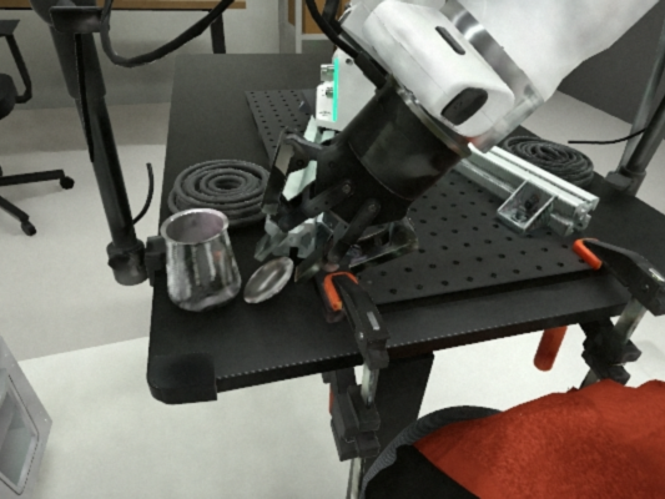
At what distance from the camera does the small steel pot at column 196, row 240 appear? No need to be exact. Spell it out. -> Forty centimetres
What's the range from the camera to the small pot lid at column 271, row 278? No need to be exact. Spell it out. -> Thirty-nine centimetres
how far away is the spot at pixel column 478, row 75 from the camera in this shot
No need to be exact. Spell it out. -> Twenty-three centimetres
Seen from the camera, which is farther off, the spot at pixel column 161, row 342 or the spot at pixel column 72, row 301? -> The spot at pixel column 72, row 301
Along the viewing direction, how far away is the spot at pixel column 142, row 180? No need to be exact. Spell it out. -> Two hundred twelve centimetres
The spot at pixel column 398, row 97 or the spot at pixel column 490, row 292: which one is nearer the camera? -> The spot at pixel column 398, row 97
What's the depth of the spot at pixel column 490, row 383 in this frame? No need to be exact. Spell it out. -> One hundred twenty-seven centimetres
